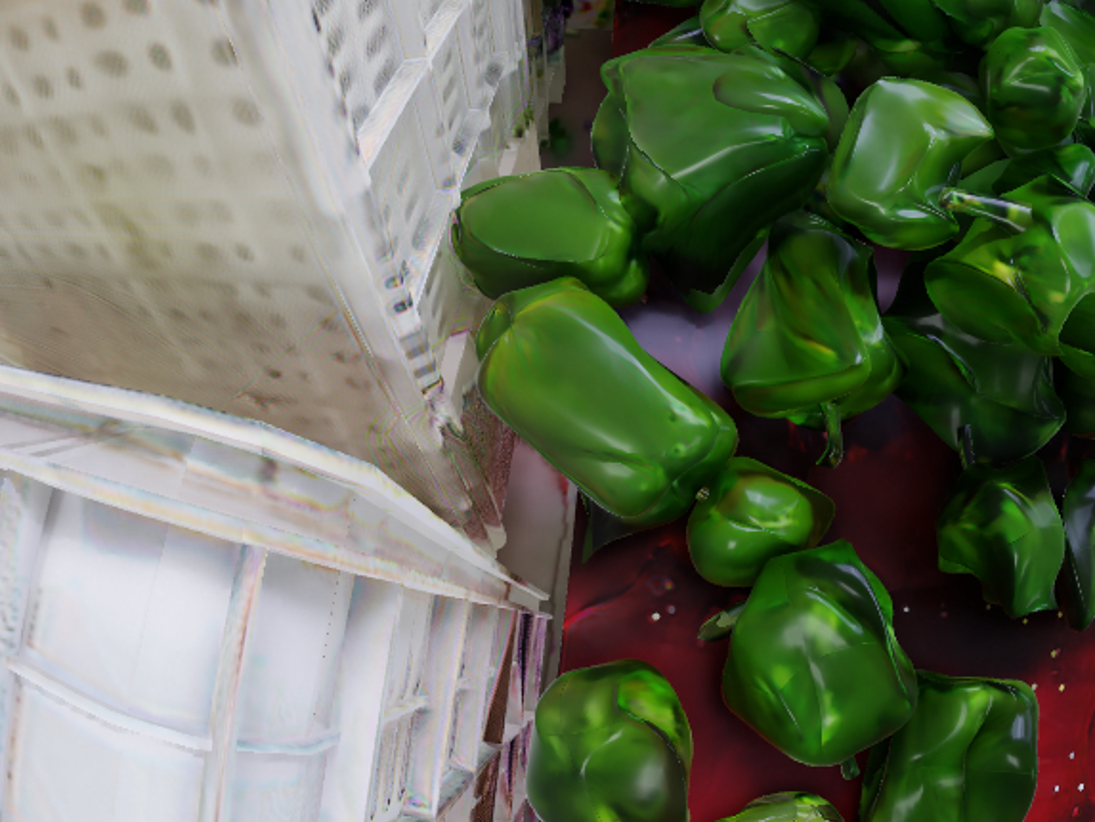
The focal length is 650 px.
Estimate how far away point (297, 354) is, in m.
0.29
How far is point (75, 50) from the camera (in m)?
0.15
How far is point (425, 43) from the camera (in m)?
0.25
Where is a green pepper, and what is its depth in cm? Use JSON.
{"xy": [528, 373], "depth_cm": 26.7}
